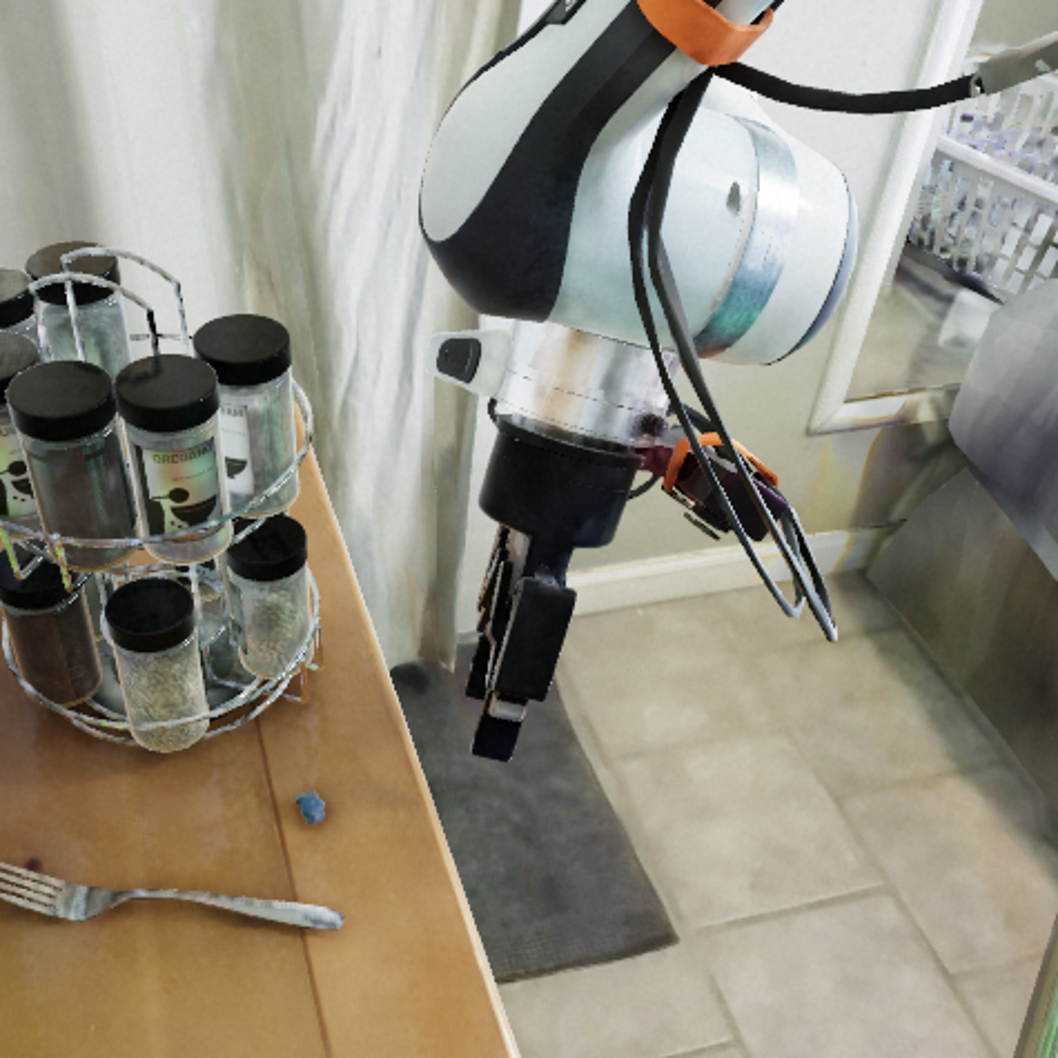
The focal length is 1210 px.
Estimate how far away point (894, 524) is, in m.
2.171
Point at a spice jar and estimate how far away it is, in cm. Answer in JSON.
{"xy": [152, 644], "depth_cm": 60.4}
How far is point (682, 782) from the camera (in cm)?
183.4
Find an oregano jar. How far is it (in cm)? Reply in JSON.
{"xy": [185, 495], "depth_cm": 55.0}
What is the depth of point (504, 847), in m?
1.726
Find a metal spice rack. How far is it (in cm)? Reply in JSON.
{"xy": [110, 700], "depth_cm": 69.9}
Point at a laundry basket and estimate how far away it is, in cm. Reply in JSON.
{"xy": [1010, 214], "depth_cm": 206.9}
